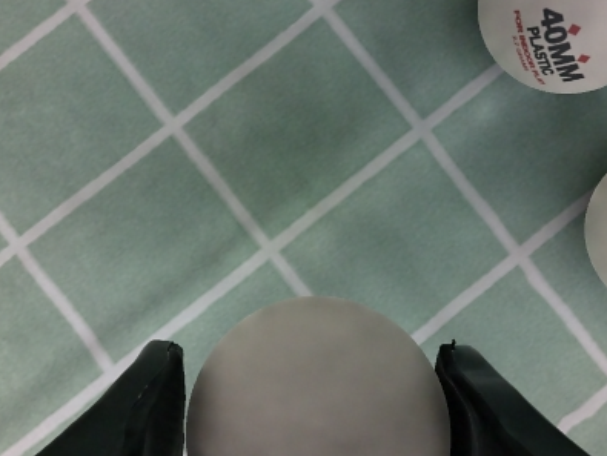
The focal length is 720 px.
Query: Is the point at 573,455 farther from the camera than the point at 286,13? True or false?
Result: False.
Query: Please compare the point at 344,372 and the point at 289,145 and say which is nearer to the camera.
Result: The closer one is the point at 344,372.
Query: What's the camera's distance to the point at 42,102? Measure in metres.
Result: Depth: 0.177 m.
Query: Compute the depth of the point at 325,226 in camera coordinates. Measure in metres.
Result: Approximately 0.177 m.
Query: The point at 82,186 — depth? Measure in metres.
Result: Somewhere near 0.178 m.
